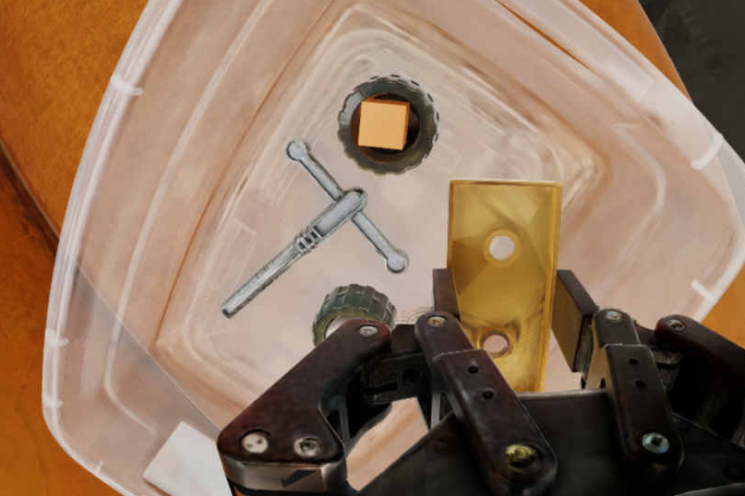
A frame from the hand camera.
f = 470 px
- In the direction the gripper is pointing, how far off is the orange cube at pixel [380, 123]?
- 10.6 cm
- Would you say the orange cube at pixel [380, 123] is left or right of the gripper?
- left
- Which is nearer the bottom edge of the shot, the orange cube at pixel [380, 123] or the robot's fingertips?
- the robot's fingertips
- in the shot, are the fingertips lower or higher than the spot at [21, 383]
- higher
